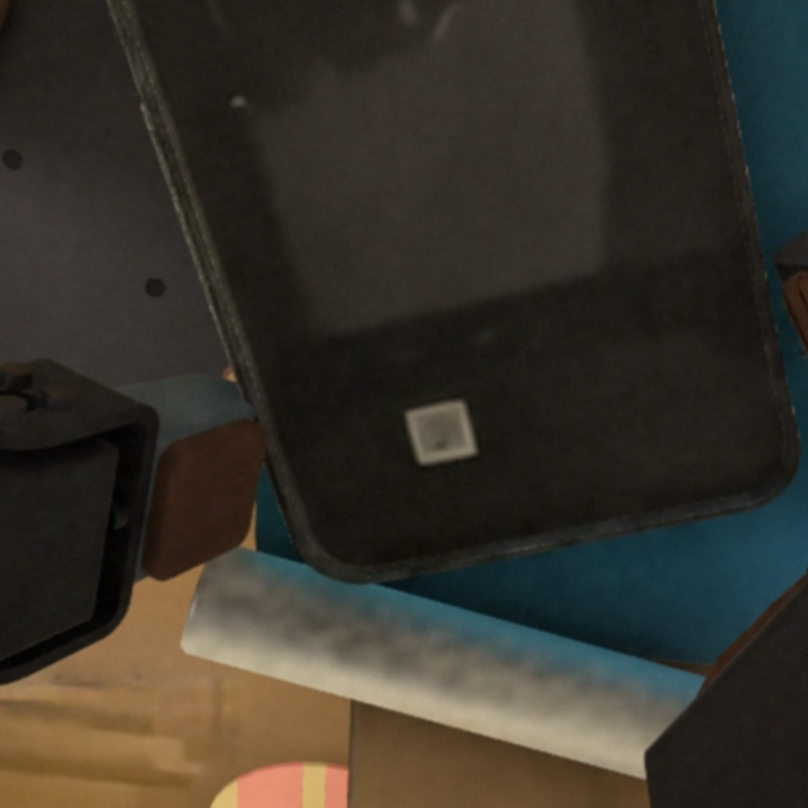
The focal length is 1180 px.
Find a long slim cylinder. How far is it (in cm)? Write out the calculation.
Position in the image: (607, 702)
Edge pixels: (426, 718), (457, 607)
Size in the image = √((457 − 426)² + (718 − 607)²) = 115 px
Real size ≈ 1.9 cm
Depth = focal length × real size ÷ size in the image = 1180 × 1.9 ÷ 115 = 19.5 cm
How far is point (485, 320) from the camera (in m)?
0.157
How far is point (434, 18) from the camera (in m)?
0.145
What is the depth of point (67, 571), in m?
0.135
